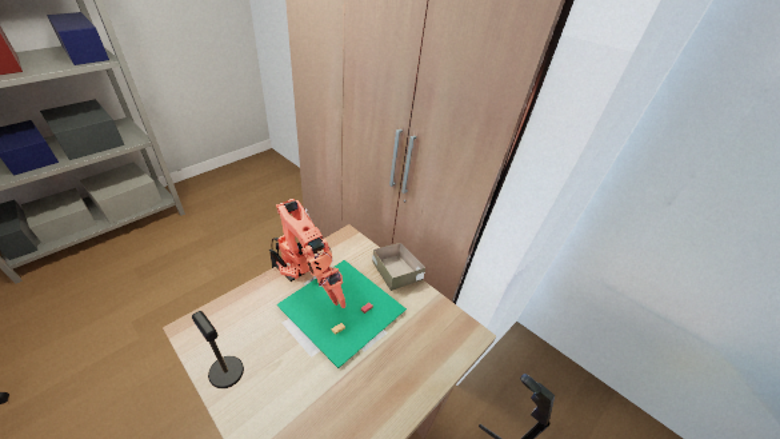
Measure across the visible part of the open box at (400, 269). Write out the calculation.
Real size ≈ 14.0 cm
Edge pixels: (386, 246), (410, 284)
Size in the image = √((410 − 386)² + (284 − 246)²) = 45 px
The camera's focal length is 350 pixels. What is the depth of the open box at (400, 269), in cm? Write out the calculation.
Distance = focal length × real size ÷ size in the image = 350 × 14.0 ÷ 45 = 108.9 cm
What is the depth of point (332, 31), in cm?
114.9
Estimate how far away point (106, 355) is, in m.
1.641
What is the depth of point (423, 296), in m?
1.025
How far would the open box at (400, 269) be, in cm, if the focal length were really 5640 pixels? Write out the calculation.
Distance = focal length × real size ÷ size in the image = 5640 × 14.0 ÷ 45 = 1754.7 cm
